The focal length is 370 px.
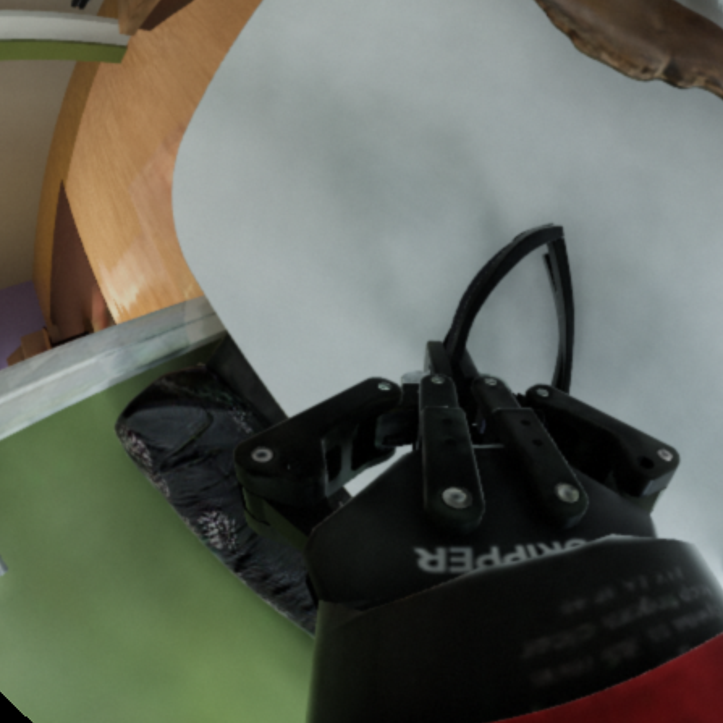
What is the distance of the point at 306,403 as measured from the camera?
29.3 cm

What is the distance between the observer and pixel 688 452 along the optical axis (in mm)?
151

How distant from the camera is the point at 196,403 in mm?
619

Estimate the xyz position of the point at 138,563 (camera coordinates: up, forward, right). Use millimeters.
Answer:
(-412, 560, -441)

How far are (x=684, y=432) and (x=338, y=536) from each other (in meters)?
0.20

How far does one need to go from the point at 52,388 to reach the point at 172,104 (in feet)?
4.44

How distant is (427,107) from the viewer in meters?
0.16

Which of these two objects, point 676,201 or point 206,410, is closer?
point 676,201

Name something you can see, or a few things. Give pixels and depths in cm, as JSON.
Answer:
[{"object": "black sunglasses", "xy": [553, 232], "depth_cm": 12.0}]

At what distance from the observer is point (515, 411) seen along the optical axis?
0.316 feet

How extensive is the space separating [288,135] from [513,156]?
148 mm

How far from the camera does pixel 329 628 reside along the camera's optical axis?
0.05 metres

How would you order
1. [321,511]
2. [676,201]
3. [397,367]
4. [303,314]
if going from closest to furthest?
[321,511]
[676,201]
[397,367]
[303,314]

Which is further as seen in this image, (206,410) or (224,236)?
(206,410)

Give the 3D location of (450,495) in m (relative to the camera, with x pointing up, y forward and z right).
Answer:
(-0.027, 0.068, 0.017)

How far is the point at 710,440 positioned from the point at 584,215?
0.504 feet

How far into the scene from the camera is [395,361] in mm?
233

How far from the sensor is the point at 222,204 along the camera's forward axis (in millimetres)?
263
